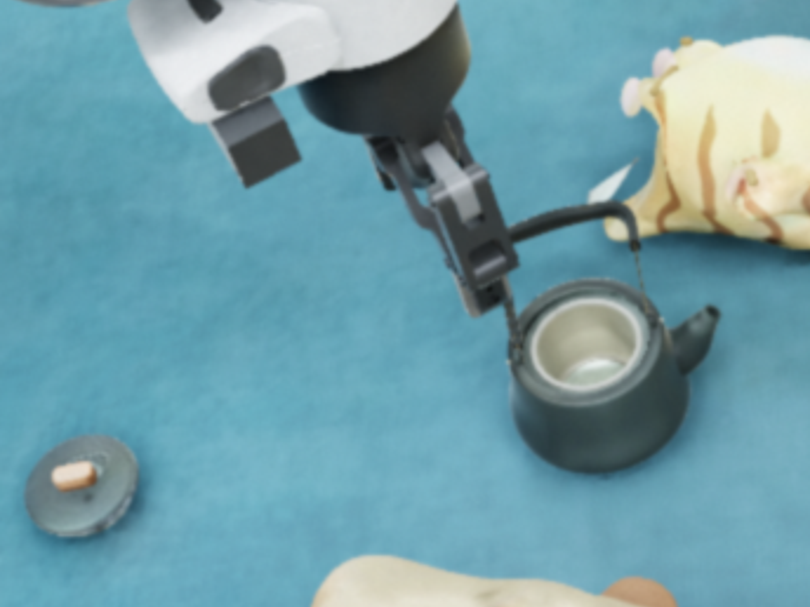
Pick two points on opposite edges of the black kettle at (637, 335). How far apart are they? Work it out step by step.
Real size ≈ 10.5 cm
Edges: (508, 342), (715, 332)
Size in pixels = √((715 - 508)² + (342 - 332)²) = 207 px
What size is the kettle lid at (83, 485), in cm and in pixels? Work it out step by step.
Real size ≈ 6.2 cm
Edges: (25, 485), (136, 485)
Size in pixels = 136 - 25 = 111 px
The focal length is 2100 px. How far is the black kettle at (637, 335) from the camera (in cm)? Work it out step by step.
Depth = focal length × real size / size in pixels = 2100 × 10.5 / 207 = 106.5 cm
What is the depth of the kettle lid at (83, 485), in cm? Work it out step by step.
Depth = focal length × real size / size in pixels = 2100 × 6.2 / 111 = 117.3 cm
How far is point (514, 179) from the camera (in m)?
1.211
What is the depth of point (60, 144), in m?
1.289
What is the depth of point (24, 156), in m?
1.288
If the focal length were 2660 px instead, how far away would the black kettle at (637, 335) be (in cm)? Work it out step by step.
Depth = focal length × real size / size in pixels = 2660 × 10.5 / 207 = 134.9 cm
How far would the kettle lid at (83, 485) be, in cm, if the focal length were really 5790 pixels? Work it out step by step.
Depth = focal length × real size / size in pixels = 5790 × 6.2 / 111 = 323.4 cm
